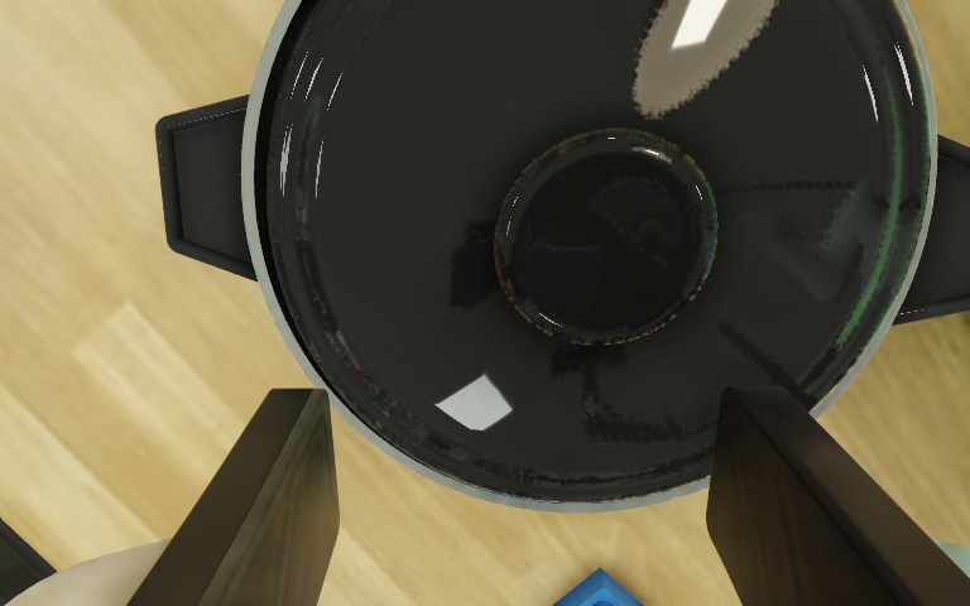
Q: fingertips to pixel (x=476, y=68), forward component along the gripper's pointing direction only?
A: 3.2 cm
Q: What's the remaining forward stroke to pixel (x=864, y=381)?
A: 9.3 cm
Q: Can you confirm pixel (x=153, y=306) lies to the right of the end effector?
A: no
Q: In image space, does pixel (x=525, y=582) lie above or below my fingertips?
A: below
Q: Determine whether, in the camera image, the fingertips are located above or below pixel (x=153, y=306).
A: below
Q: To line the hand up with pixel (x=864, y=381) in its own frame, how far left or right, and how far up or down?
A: 10.5 cm to the right; 3.7 cm down
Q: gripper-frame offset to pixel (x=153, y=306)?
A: 10.4 cm to the left; 1.8 cm down; 10.5 cm forward
